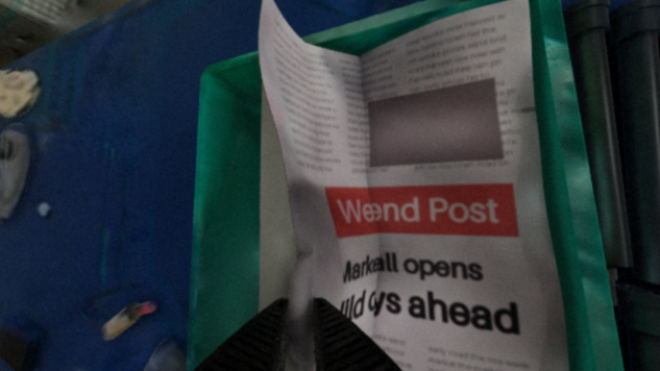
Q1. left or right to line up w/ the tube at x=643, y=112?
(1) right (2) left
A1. 1

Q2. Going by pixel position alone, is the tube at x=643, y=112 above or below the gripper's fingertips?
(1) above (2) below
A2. 1

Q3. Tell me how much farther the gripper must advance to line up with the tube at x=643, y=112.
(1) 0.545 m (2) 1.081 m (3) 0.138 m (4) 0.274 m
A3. 3

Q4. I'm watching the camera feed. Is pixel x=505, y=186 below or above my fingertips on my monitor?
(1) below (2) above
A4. 2

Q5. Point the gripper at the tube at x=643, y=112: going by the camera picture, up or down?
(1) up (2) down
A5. 1

